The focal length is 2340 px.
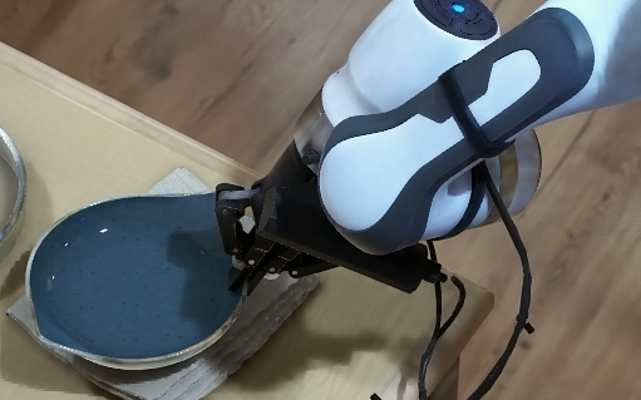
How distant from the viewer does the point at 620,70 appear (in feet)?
5.056

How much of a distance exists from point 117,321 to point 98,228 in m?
0.100

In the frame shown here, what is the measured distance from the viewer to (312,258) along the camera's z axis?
1.924 meters

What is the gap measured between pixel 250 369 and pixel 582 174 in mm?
1182

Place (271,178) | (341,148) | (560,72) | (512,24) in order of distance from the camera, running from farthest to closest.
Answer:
(512,24) > (271,178) > (341,148) > (560,72)

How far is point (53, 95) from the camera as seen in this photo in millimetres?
2143

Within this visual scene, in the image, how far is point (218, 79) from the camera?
3164mm

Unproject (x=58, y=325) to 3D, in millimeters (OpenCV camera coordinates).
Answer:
(-215, 103, 1925)

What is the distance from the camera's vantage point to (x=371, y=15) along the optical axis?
10.600 ft

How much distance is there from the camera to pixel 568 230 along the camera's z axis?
3003 millimetres

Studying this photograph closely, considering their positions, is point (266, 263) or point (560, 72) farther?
point (266, 263)

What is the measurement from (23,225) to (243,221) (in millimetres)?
194

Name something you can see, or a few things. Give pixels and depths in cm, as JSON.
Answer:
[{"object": "bowl", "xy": [126, 256], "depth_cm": 198.1}]

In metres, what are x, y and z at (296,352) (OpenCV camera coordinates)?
(-0.020, 0.129, 1.969)

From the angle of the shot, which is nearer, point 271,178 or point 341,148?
point 341,148

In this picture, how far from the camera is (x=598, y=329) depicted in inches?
114.54

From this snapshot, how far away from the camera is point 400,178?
63.95 inches
